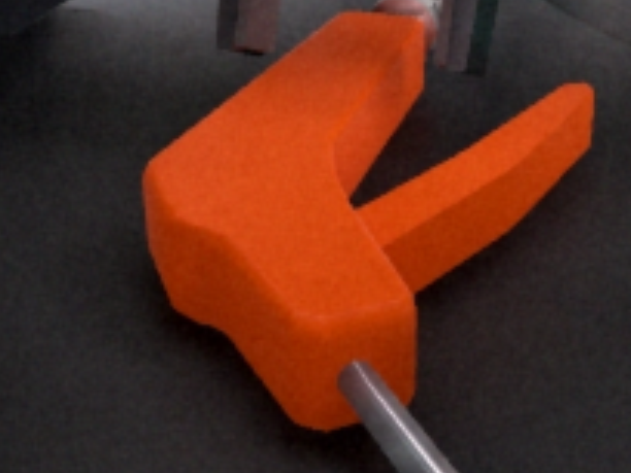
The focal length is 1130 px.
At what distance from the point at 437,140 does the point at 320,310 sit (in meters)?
0.11

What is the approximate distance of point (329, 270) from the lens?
0.17m

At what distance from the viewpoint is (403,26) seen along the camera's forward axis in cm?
27.5

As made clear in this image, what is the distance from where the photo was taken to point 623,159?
0.25 m

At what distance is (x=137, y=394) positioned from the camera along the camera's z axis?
0.582 feet

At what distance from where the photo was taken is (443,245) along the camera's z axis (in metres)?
0.20

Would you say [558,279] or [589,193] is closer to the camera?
[558,279]

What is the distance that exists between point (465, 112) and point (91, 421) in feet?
0.46

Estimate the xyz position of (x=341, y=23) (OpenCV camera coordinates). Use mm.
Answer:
(7, -53, 279)

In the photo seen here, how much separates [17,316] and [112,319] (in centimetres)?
1.7

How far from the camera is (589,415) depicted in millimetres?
171

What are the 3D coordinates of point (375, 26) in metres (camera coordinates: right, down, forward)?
(0.015, -0.052, 0.276)

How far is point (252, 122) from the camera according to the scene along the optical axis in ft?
0.73

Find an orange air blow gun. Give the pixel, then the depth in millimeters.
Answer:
(227, 196), 193 millimeters

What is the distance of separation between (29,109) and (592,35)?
0.16 m

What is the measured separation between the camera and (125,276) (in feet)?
0.69
